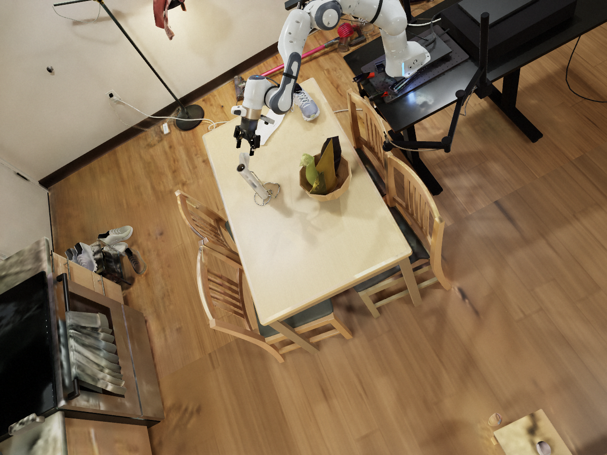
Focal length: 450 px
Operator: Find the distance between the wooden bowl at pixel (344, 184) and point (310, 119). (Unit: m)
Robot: 0.54 metres.
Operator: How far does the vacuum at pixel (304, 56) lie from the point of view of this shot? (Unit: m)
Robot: 3.73 metres.
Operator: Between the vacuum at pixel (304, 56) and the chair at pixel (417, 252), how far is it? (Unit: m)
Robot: 2.19 metres.
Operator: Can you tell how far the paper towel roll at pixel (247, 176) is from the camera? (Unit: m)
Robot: 2.14 metres.
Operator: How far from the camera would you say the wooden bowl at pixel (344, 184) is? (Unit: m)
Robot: 2.08 metres.
